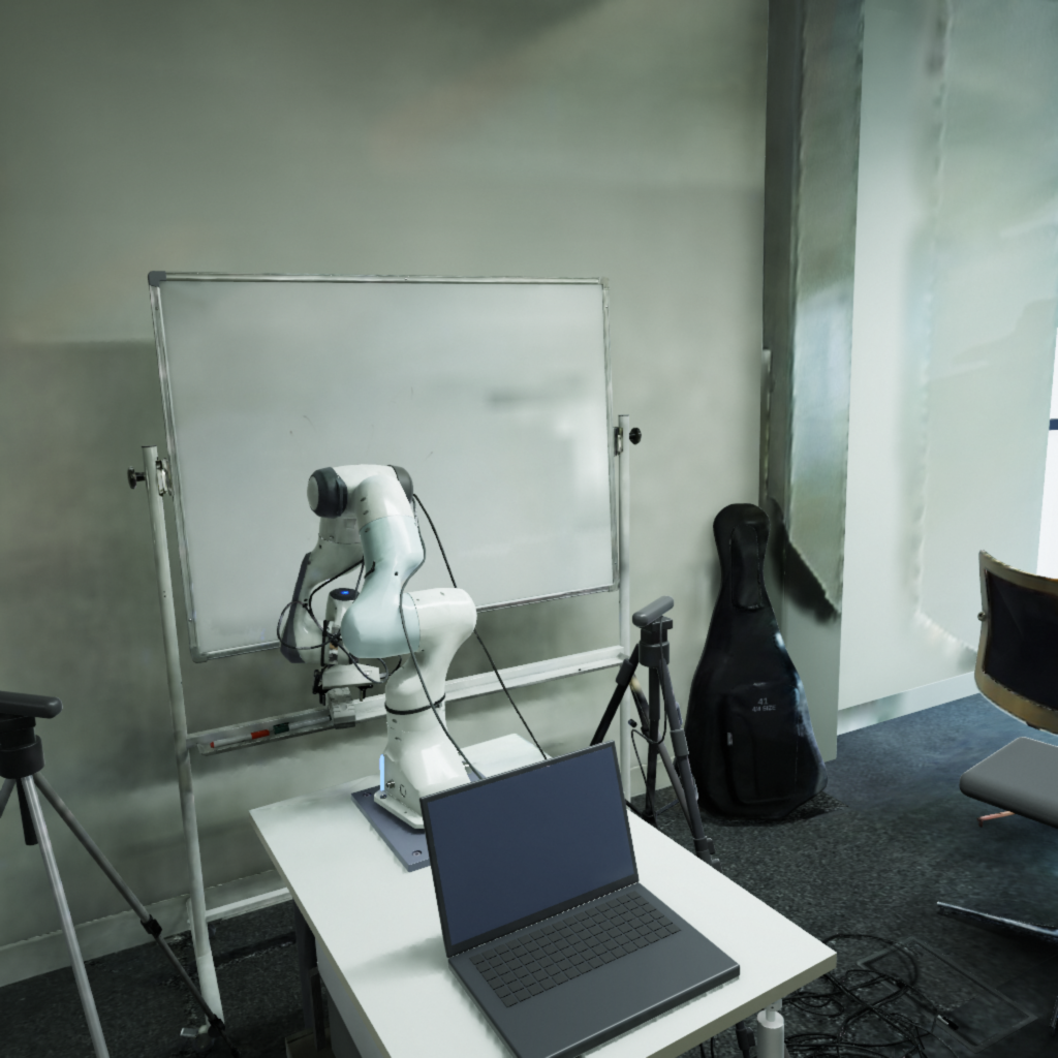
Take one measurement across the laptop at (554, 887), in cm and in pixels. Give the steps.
Real size ≈ 37.0 cm
Endpoints: (498, 773), (626, 1031)
Size in pixels = √((626 − 498)² + (1031 − 773)²) = 288 px
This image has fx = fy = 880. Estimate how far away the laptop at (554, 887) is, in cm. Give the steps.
Depth = focal length × real size ÷ size in pixels = 880 × 37.0 ÷ 288 = 113.1 cm
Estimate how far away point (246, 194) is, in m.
2.25
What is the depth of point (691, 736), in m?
2.96
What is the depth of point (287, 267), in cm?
232.9
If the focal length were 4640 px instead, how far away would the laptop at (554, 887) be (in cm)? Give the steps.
Depth = focal length × real size ÷ size in pixels = 4640 × 37.0 ÷ 288 = 596.1 cm
